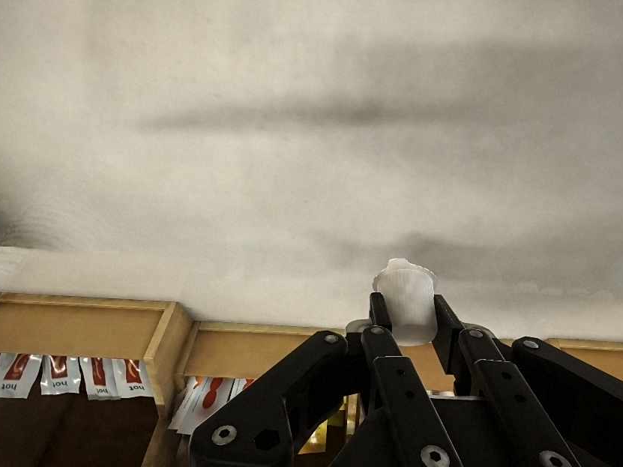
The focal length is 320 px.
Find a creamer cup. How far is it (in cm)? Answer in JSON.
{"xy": [415, 304], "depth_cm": 14.7}
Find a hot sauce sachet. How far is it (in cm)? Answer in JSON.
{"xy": [10, 372], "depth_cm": 26.3}
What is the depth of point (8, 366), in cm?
26.6
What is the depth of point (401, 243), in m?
0.205
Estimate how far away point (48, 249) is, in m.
0.227
